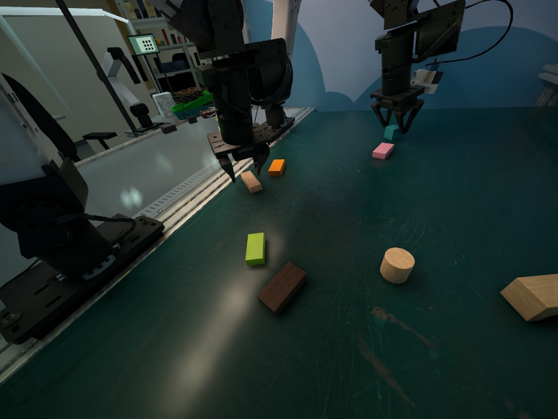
Comparing the natural wood arch block at <525, 293> and the pink block at <377, 153>, the smaller distance from the camera belongs to the natural wood arch block.
The real-world distance between the dark brown wood block at <277, 295> and the natural wood cylinder block at <396, 260> is approximately 13.7 cm.
Between the green block at <259, 253> and the natural wood cylinder block at <396, 260>, the lens is nearest to the natural wood cylinder block.
From the viewpoint of this photo, the surface at <190, 308> is 23.7 cm away.
